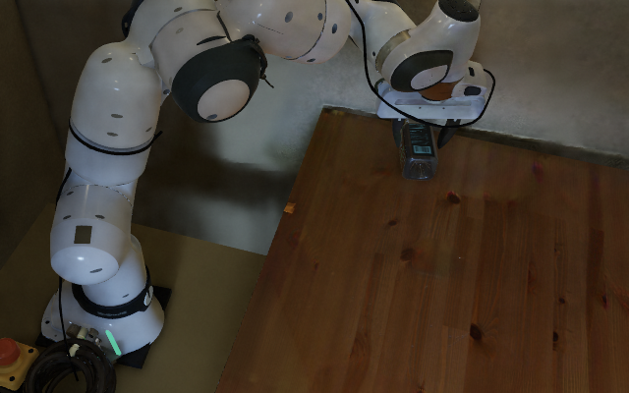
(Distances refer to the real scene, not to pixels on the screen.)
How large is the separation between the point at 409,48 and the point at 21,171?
104.9 cm

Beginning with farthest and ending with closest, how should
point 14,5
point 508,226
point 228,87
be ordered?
point 14,5
point 508,226
point 228,87

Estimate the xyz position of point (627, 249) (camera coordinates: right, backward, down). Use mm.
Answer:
(593, -1265, 100)

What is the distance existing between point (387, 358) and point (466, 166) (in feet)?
1.598

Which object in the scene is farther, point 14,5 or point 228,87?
point 14,5

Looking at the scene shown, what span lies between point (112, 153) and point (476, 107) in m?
0.686

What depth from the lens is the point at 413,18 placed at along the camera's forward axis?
130.9cm

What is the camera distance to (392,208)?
1299 mm

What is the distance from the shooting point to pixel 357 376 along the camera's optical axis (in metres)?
1.059

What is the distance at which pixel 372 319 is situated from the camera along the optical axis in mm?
1130

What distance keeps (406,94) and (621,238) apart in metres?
0.505

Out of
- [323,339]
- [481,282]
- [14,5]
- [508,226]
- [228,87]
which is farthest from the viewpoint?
[14,5]

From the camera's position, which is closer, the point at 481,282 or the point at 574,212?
the point at 481,282

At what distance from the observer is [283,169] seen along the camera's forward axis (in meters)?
1.686

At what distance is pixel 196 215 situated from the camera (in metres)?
1.895

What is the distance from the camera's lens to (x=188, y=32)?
79.2 cm

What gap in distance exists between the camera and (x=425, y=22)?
1.061 metres

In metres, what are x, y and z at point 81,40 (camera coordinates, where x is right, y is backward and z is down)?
(-0.526, -1.504, -0.351)

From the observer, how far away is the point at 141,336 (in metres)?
1.220

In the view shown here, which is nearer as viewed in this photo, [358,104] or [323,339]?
[323,339]

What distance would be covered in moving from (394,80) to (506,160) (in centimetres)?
45.1

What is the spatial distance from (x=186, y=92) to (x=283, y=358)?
1.610 ft

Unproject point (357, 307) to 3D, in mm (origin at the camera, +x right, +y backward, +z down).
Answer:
(73, -1145, 190)
